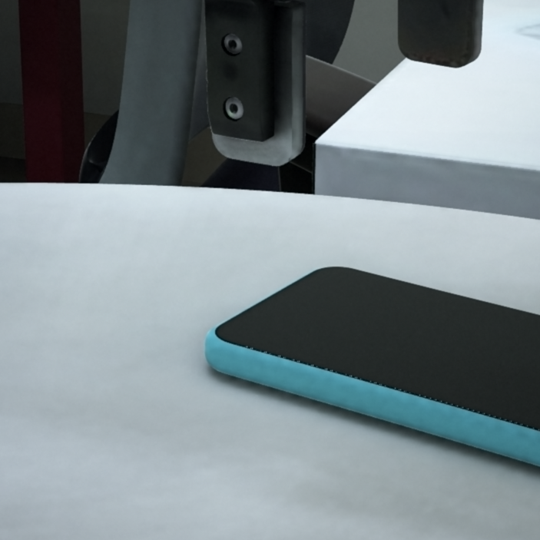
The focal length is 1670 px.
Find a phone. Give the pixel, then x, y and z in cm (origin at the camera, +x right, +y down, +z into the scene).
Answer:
(487, 365), at (5.8, 2.5, 44.6)

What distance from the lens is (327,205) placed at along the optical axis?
0.592 m

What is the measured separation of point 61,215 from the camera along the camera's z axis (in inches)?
22.82

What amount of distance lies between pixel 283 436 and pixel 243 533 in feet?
0.161

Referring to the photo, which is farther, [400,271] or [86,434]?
[400,271]

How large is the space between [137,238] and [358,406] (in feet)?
0.483

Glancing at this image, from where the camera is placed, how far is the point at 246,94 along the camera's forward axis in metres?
0.366

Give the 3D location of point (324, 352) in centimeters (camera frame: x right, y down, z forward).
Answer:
(1.5, 2.2, 45.3)

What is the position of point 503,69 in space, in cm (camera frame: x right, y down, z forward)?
(10.9, -9.3, 77.8)

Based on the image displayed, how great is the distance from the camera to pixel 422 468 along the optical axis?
41.3 cm

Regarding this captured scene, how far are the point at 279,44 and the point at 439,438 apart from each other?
0.392ft

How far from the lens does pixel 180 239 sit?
559 mm

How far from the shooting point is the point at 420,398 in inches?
16.85

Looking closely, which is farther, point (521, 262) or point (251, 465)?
point (521, 262)

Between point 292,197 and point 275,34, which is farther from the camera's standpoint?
point 292,197

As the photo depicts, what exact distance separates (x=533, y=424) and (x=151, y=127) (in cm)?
75.5

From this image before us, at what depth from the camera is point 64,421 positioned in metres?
0.435

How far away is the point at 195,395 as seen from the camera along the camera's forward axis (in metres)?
0.450
